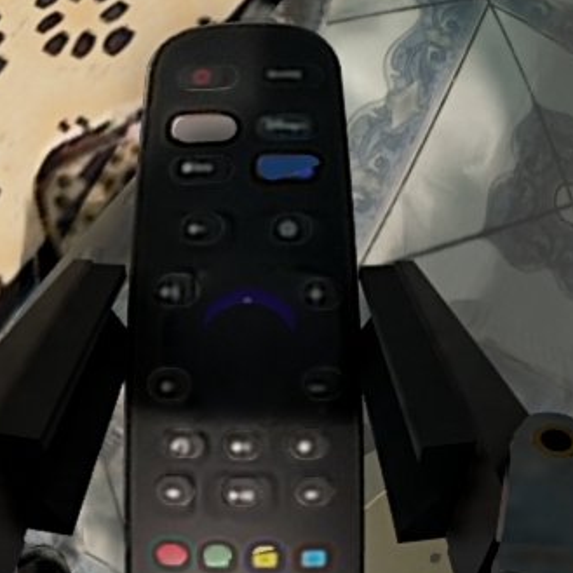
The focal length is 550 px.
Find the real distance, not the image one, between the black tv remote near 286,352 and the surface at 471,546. ~5.7 centimetres
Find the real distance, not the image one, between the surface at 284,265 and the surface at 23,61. ~9.6 centimetres
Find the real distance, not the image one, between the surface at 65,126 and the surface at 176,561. ~11.0 centimetres
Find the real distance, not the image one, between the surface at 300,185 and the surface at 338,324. ~3.1 centimetres
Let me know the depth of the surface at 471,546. ~6.8 centimetres
